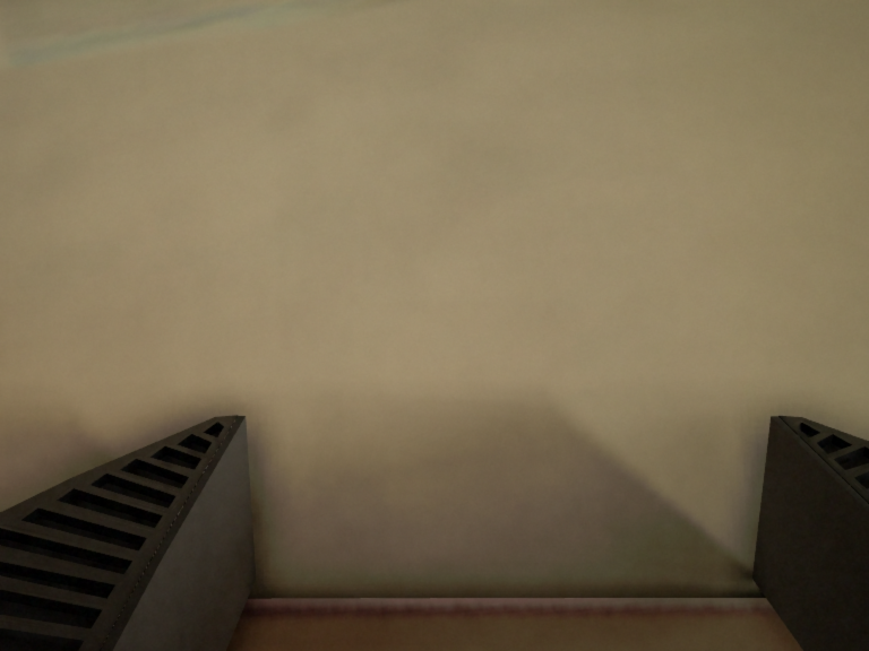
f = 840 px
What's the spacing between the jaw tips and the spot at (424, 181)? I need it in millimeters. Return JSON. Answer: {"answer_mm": 52}
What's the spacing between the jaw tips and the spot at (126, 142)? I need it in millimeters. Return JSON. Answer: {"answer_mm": 87}
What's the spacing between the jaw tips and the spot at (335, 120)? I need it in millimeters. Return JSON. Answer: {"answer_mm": 68}
